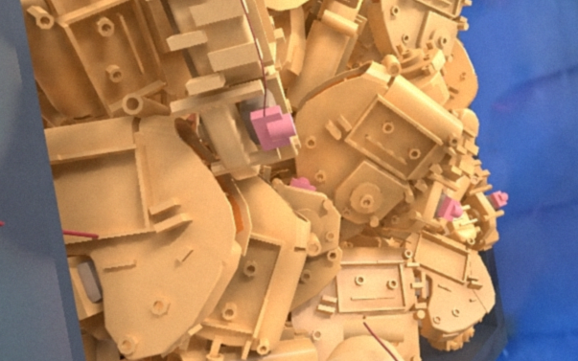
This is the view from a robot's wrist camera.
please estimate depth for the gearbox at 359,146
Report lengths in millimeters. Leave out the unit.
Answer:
214
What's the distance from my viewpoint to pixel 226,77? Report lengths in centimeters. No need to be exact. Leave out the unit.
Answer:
13
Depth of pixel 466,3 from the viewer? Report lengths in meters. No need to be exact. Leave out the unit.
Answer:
0.29
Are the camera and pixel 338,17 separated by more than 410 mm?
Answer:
No
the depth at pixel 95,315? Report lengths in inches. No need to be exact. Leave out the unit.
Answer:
7
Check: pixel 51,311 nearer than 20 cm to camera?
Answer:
Yes
